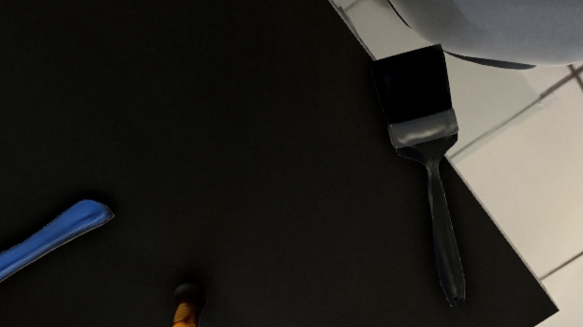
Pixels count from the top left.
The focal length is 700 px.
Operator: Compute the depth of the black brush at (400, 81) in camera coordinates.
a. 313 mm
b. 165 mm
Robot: a.
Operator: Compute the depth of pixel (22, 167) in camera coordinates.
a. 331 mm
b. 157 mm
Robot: a.
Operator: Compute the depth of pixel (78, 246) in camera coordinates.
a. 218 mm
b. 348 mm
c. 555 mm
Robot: b.
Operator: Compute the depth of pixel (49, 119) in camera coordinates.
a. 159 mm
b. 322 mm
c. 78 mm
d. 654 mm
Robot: b.
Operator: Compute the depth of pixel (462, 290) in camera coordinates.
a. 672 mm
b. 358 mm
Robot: b.
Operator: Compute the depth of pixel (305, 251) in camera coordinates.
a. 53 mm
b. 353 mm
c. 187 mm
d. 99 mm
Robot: b.
